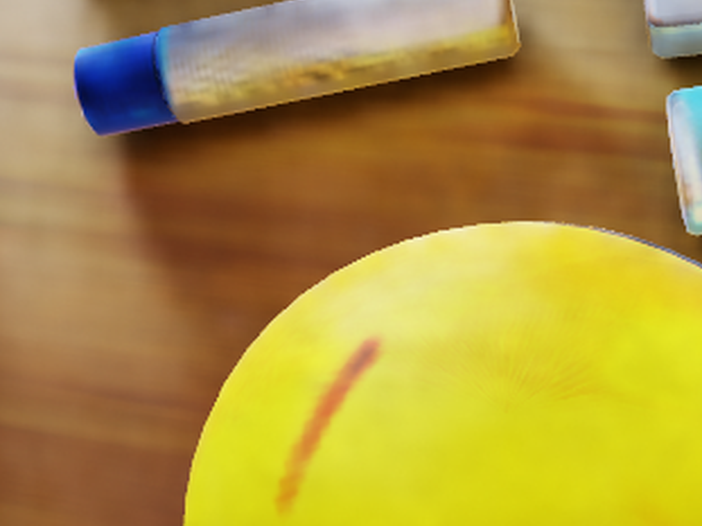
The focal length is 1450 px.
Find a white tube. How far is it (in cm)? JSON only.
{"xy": [330, 39], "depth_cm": 40.1}
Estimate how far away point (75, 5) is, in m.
0.458
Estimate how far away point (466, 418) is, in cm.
22.2
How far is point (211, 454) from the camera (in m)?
0.250
